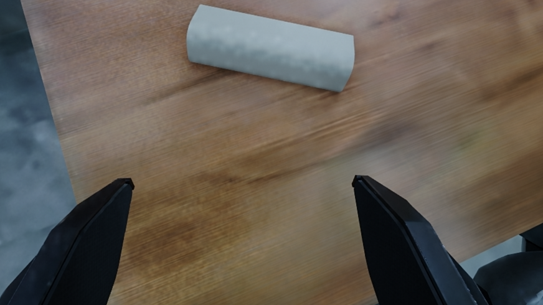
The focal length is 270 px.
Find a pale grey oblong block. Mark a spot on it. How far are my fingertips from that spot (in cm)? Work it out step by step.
Where the fingertips would meet: at (246, 180), depth ≈ 10.1 cm
Pale grey oblong block: at (235, 52), depth ≈ 26.5 cm
Ahead = object depth − fingertip depth = 26.5 − 10.1 = 16.4 cm
Right of the fingertips ≈ -1.4 cm
Down from the fingertips ≈ -10.6 cm
Distance = √(ahead² + right² + down²) = √(16.4² + (-1.4)² + (-10.6)²) = 19.6 cm
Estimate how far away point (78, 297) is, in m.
0.07
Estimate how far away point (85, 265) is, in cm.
7.1
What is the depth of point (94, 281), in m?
0.07
